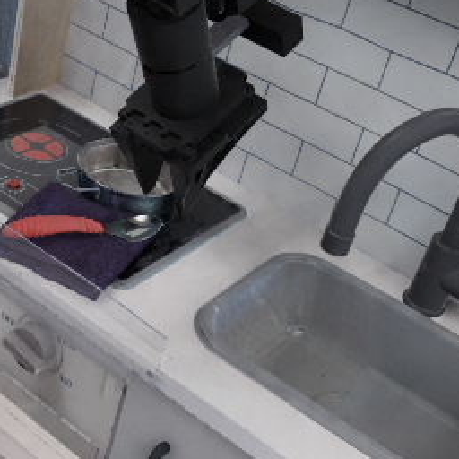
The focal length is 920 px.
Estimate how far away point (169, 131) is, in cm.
72.9
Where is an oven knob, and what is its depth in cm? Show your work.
Position in the image: (29, 341)
Endpoints: (16, 327), (49, 365)
Size in pixels = √((49 - 16)² + (365 - 327)²) = 50 px
Actual size ≈ 4.1 cm
Distance = focal length × actual size / size in pixels = 920 × 4.1 / 50 = 75.4 cm
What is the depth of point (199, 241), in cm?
79.8
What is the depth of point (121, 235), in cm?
76.0
